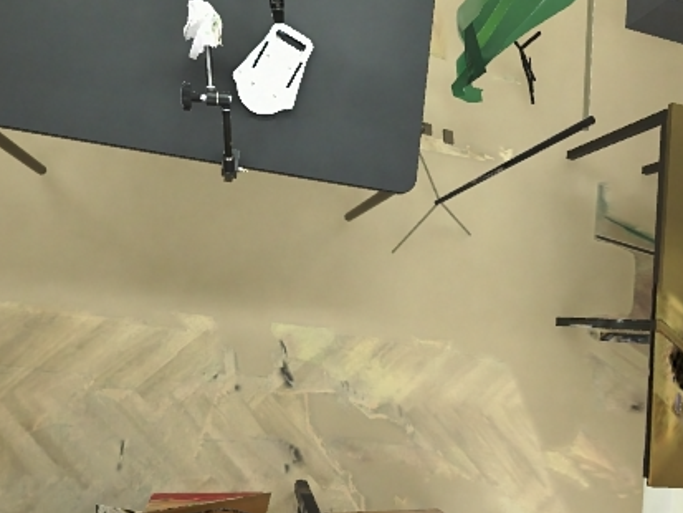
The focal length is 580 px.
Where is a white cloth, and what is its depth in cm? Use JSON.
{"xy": [210, 30], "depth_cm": 147.5}
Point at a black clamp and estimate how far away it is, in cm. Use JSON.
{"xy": [230, 167], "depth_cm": 160.4}
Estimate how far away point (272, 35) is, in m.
1.721
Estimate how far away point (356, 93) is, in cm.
180.2
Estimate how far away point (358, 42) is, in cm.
181.5
